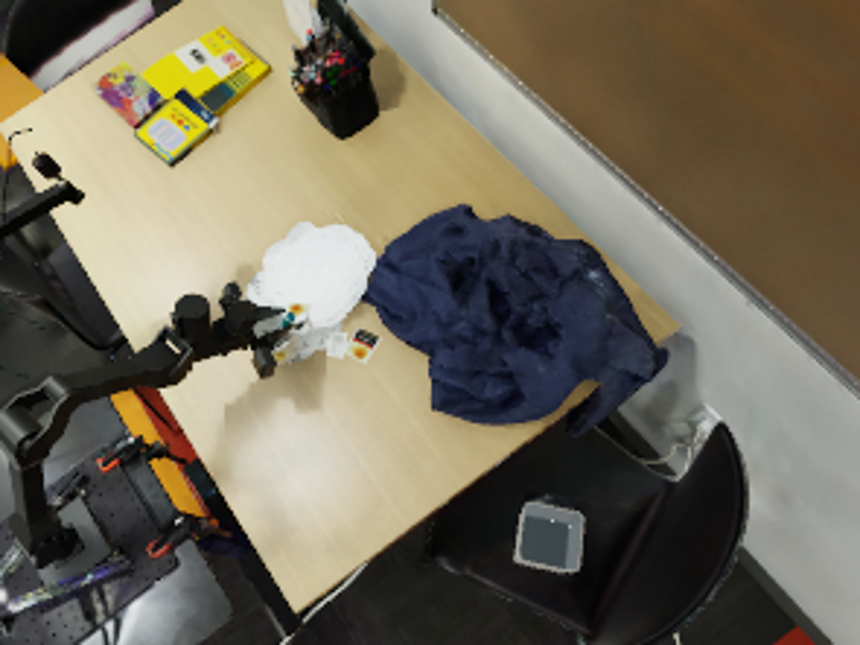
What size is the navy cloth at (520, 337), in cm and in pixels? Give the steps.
Actual size ≈ 55.4 cm
Opposite edges: (433, 213), (586, 431)
Apparent size = √((586 − 433)² + (431 − 213)²) = 266 px
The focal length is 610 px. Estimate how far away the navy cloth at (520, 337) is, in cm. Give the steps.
Distance from the camera = focal length × actual size / apparent size = 610 × 55.4 / 266 = 127.0 cm
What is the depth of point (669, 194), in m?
1.005
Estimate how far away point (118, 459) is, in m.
1.231
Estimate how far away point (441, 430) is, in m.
1.179
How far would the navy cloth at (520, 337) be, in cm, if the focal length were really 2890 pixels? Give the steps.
Distance from the camera = focal length × actual size / apparent size = 2890 × 55.4 / 266 = 601.9 cm
